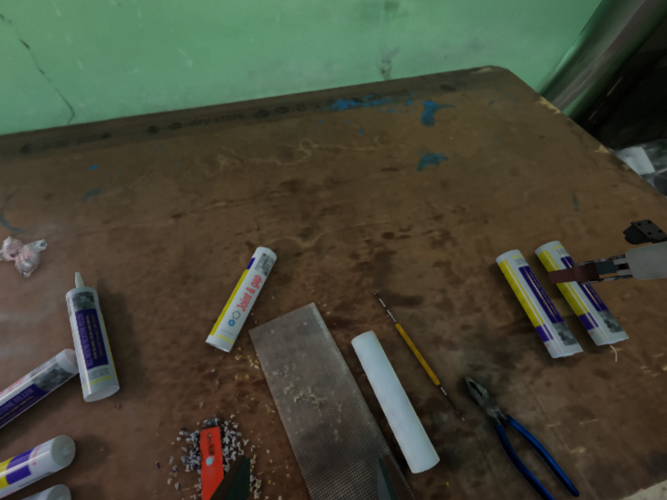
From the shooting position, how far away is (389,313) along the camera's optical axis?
0.55 metres

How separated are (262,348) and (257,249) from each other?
8.04 inches

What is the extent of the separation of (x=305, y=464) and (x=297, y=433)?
45 millimetres

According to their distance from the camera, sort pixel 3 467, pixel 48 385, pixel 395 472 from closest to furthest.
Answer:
1. pixel 395 472
2. pixel 3 467
3. pixel 48 385

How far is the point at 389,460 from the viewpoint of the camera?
139mm

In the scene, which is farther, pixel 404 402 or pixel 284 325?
pixel 284 325

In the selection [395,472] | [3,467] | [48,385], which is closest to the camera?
[395,472]

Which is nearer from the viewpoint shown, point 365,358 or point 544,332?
point 365,358

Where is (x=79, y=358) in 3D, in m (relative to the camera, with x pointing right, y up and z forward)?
(-0.445, -0.198, 0.431)

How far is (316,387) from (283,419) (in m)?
0.07

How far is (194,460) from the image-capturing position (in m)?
0.39

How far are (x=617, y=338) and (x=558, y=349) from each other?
0.355 feet

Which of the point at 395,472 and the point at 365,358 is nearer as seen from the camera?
the point at 395,472

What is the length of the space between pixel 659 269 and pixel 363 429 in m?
0.45

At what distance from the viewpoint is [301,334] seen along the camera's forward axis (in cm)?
51.5

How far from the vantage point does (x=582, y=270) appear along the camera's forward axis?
40.5cm

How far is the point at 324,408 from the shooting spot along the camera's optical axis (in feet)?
1.46

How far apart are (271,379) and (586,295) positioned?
24.76 inches

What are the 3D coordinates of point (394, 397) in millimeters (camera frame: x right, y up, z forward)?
(95, -251, 424)

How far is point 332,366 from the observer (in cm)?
48.5

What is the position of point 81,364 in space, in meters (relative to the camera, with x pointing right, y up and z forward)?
(-0.437, -0.206, 0.425)

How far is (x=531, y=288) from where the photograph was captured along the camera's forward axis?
552 mm

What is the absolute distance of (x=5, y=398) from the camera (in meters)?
0.39
